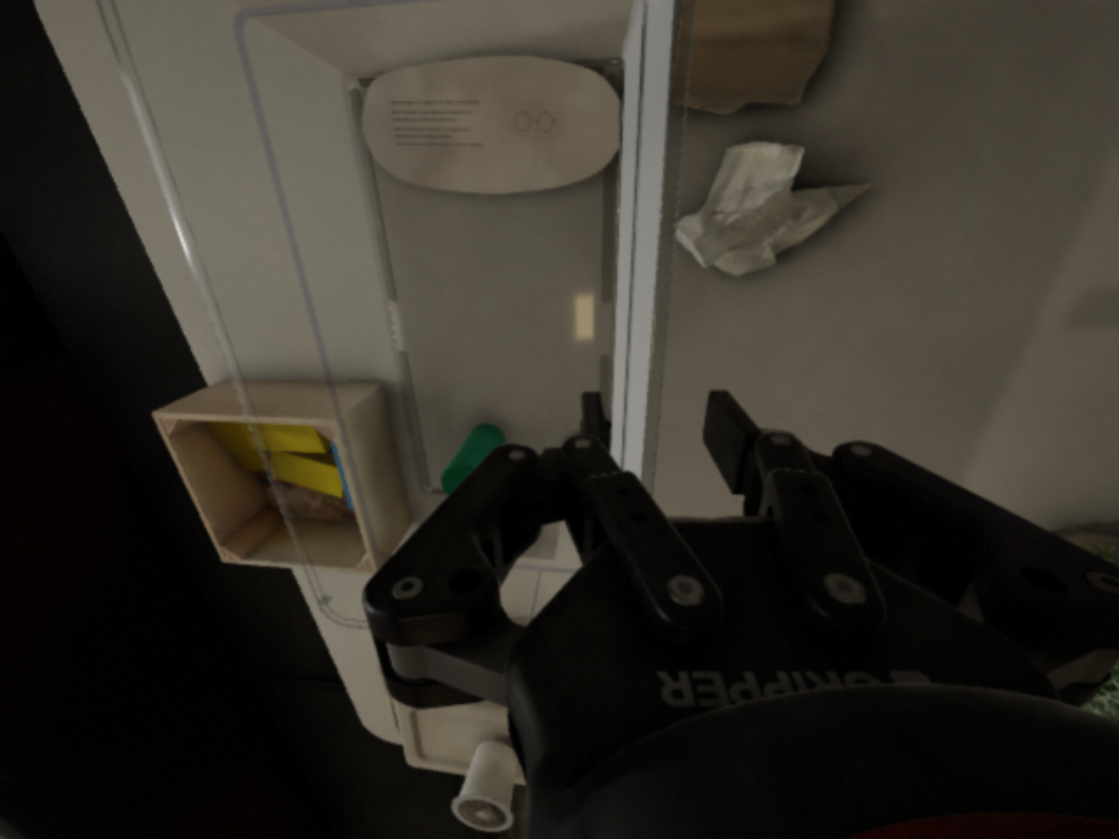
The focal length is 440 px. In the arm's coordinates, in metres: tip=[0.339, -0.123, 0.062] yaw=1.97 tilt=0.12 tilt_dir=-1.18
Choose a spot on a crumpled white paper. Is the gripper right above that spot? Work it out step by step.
Crumpled white paper: at (770, 219)
Spot straight below the gripper: (648, 394)
Gap right in the picture ≈ 0.061 m
Gap up in the picture ≈ 0.062 m
Picture right, in the arm's axes = (cos(yaw), sin(yaw)) = (cos(1.97), sin(1.97)) = (-0.389, 0.921)
Picture up, in the arm's axes = (-sin(yaw), cos(yaw)) = (-0.921, -0.389)
Move = gap right × picture right + gap up × picture up = 0.061 × (-0.389, 0.921) + 0.062 × (-0.921, -0.389) = (-0.081, 0.032) m
New position = tip + move = (0.339, -0.123) + (-0.081, 0.032) = (0.258, -0.091) m
Distance to move = √((-0.081)² + 0.032²) = 0.087 m
Lined up (within 0.02 m)? 0.087 ≥ 0.02, so no
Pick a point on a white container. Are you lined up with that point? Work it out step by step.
White container: at (493, 787)
Spot straight below the gripper: (648, 394)
Gap right in the picture ≈ -0.100 m
Gap up in the picture ≈ -0.347 m
Picture right, in the arm's axes = (cos(yaw), sin(yaw)) = (cos(1.97), sin(1.97)) = (-0.389, 0.921)
Picture up, in the arm's axes = (-sin(yaw), cos(yaw)) = (-0.921, -0.389)
Move = gap right × picture right + gap up × picture up = -0.100 × (-0.389, 0.921) + (-0.347) × (-0.921, -0.389) = (0.358, 0.043) m
New position = tip + move = (0.339, -0.123) + (0.358, 0.043) = (0.697, -0.080) m
Distance to move = √(0.358² + 0.043²) = 0.361 m
Lined up (within 0.02 m)? 0.361 ≥ 0.02, so no
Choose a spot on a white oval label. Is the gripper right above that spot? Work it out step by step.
White oval label: at (455, 144)
Spot straight below the gripper: (648, 394)
Gap right in the picture ≈ -0.108 m
Gap up in the picture ≈ 0.103 m
Picture right, in the arm's axes = (cos(yaw), sin(yaw)) = (cos(1.97), sin(1.97)) = (-0.389, 0.921)
Picture up, in the arm's axes = (-sin(yaw), cos(yaw)) = (-0.921, -0.389)
Move = gap right × picture right + gap up × picture up = -0.108 × (-0.389, 0.921) + 0.103 × (-0.921, -0.389) = (-0.053, -0.140) m
New position = tip + move = (0.339, -0.123) + (-0.053, -0.140) = (0.286, -0.263) m
Distance to move = √((-0.053)² + (-0.140)²) = 0.150 m
Lined up (within 0.02 m)? 0.150 ≥ 0.02, so no
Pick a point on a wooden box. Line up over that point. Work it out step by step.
Wooden box: at (236, 516)
Spot straight below the gripper: (648, 394)
Gap right in the picture ≈ -0.315 m
Gap up in the picture ≈ -0.149 m
Picture right, in the arm's axes = (cos(yaw), sin(yaw)) = (cos(1.97), sin(1.97)) = (-0.389, 0.921)
Picture up, in the arm's axes = (-sin(yaw), cos(yaw)) = (-0.921, -0.389)
Move = gap right × picture right + gap up × picture up = -0.315 × (-0.389, 0.921) + (-0.149) × (-0.921, -0.389) = (0.260, -0.232) m
New position = tip + move = (0.339, -0.123) + (0.260, -0.232) = (0.599, -0.355) m
Distance to move = √(0.260² + (-0.232)²) = 0.348 m
Lined up before the move (within 0.02 m)? 0.348 ≥ 0.02, so no
